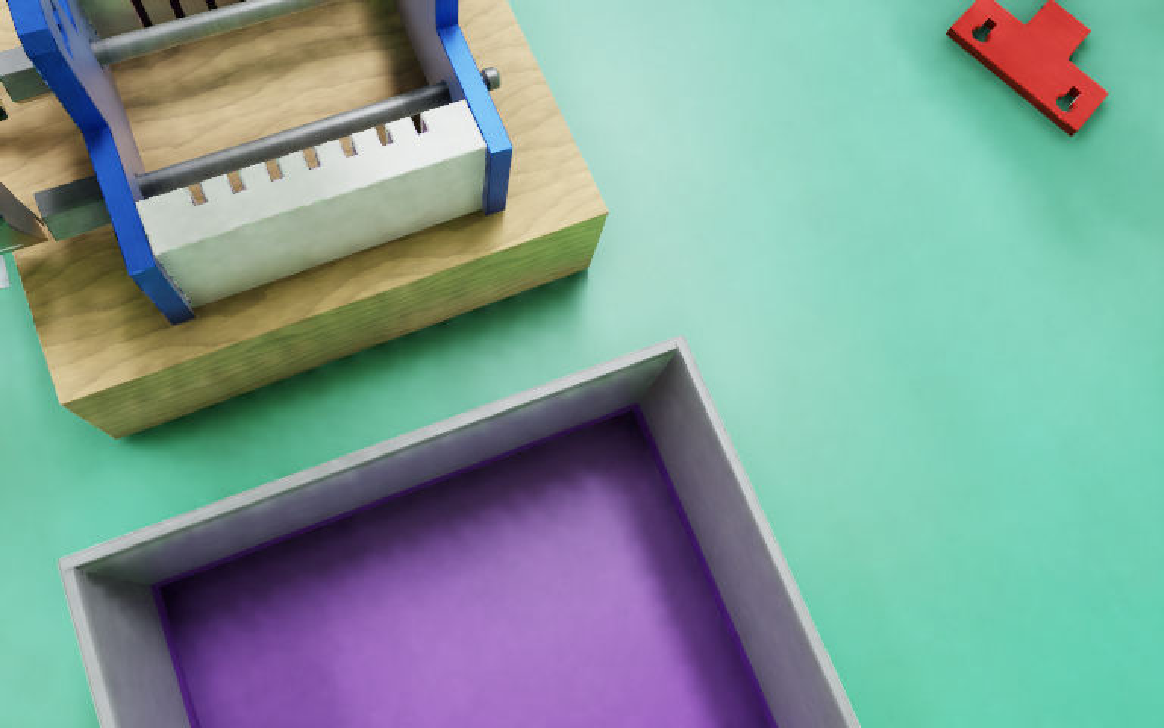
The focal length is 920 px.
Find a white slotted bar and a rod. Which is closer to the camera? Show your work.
White slotted bar: at (229, 232), depth ≈ 21.0 cm
Rod: at (150, 35), depth ≈ 23.7 cm
Comparison: 21.0 < 23.7
Closer: white slotted bar
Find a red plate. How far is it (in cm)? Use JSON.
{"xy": [1045, 73], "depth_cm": 34.3}
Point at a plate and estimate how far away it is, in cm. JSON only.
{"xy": [432, 28], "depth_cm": 23.5}
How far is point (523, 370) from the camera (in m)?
0.287
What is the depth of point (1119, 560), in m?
0.295
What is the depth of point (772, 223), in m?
0.314
